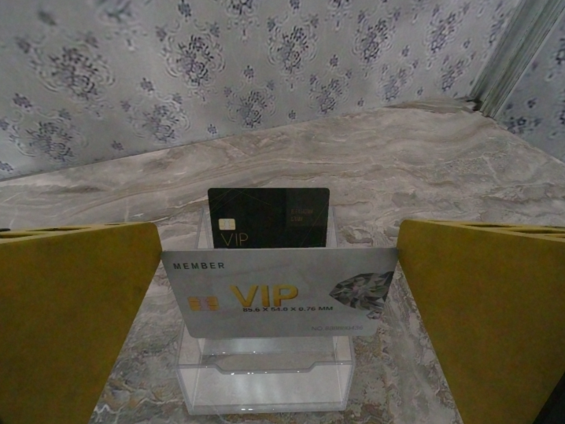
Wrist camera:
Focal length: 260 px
The camera's distance to pixel (121, 134) is greater than its distance to pixel (139, 312) by 11 centimetres.
Looking at pixel (371, 144) and the white vip card at (272, 301), what sits nearer the lens is the white vip card at (272, 301).
Depth comparison of pixel (379, 201) and pixel (389, 105): the farther is pixel (389, 105).
Measured point to point, pixel (389, 105) and the white vip card at (272, 301) are 43 centimetres apart.
The scene depth at pixel (355, 400) is 17 centimetres.
